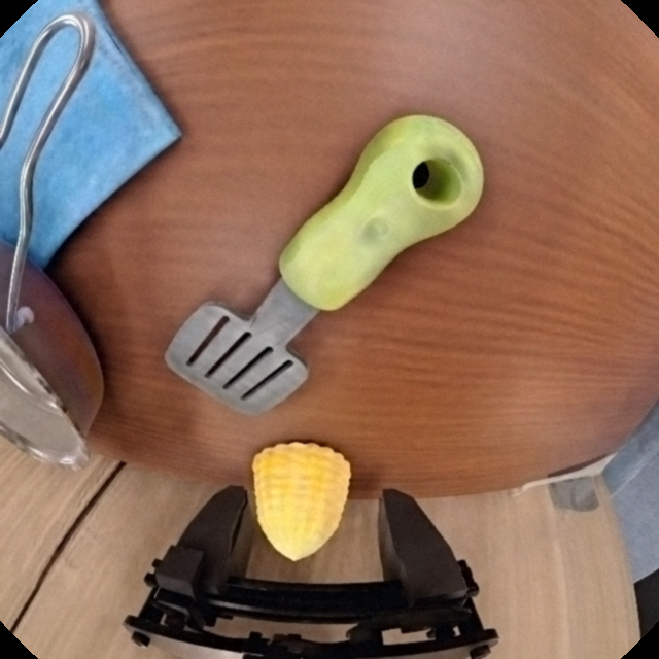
Measured left/right from the fingertips, the spot at pixel x=482, y=517 sits 8.5cm to the right.
With respect to the gripper tips, the lateral displacement of the spot at pixel x=631, y=429 is 20.7cm to the right.
The gripper's remaining advance to be level with the spot at pixel x=482, y=517 is 1.4cm.
